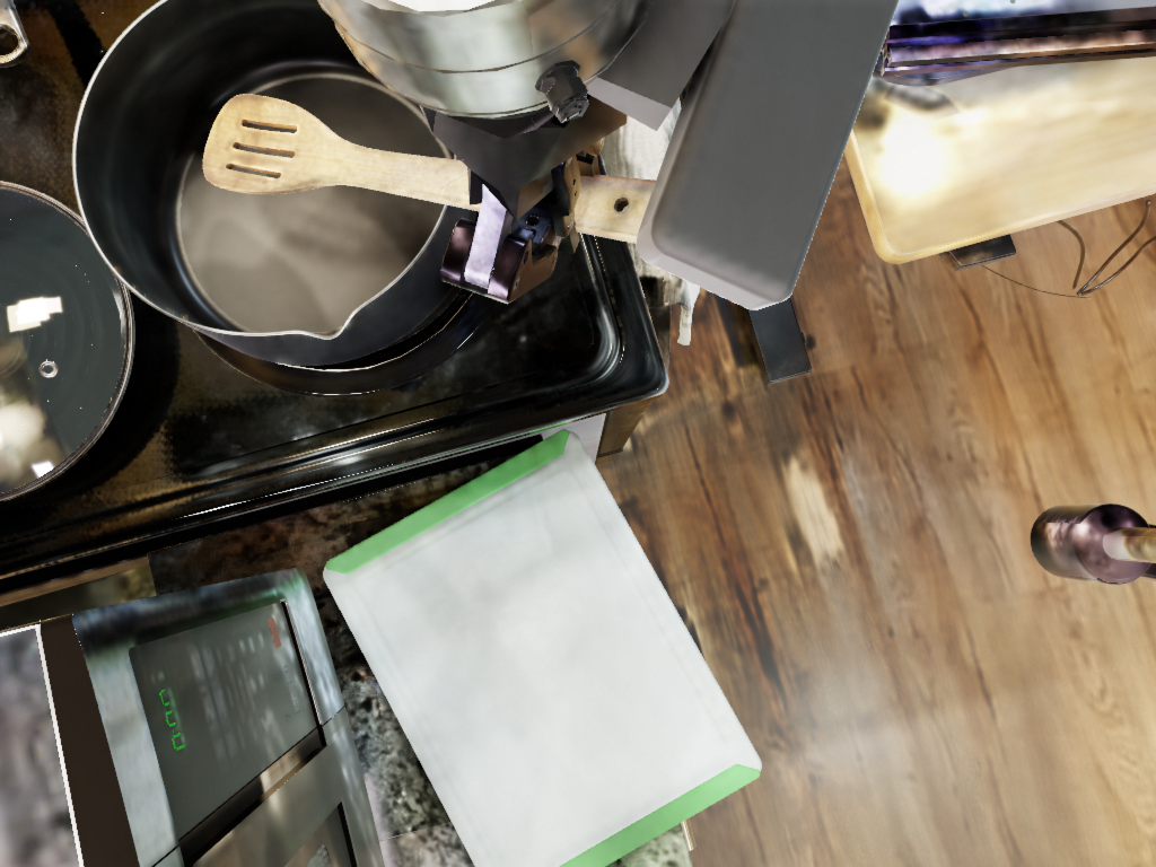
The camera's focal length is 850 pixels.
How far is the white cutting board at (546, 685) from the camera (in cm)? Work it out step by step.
Physical span: about 26.7 cm
Edges: (441, 497), (637, 847)
Apparent span = sqrt((637 - 441)^2 + (847 - 497)^2) = 401 px
Distance from the camera = focal length * physical span / apparent span = 850 * 26.7 / 401 = 56.6 cm
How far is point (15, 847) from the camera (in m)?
0.300
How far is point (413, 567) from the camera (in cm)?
58.4
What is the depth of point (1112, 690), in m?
1.413
